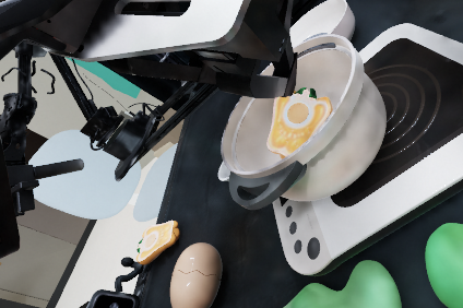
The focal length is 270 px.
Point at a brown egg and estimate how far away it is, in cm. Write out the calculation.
Position in the image: (200, 295)
Opposite edges: (172, 274), (218, 289)
Size in the image = sqrt((218 - 172)^2 + (289 - 274)^2) = 48 px
Physical size: about 4.1 cm
Distance = focal length * physical size / size in the image = 270 * 4.1 / 48 = 23.1 cm
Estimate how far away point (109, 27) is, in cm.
9.0
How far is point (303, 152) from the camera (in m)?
0.139
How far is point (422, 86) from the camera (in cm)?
18.1
